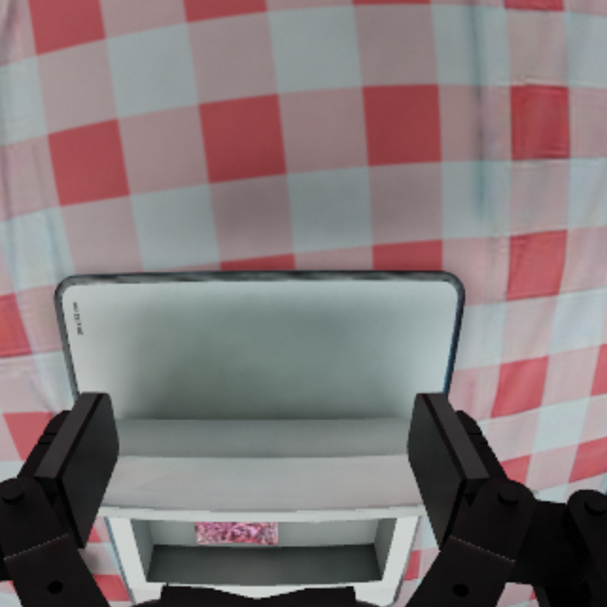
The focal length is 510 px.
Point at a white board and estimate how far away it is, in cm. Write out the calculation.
Location: (235, 343)
Opposite edges: (62, 345), (457, 345)
Apparent size = 457 - 62 = 395 px
True size ~ 22.9 cm
Distance = focal length * true size / apparent size = 510 * 22.9 / 395 = 29.6 cm
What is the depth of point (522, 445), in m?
0.320
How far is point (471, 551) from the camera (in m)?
0.071
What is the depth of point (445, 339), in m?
0.280
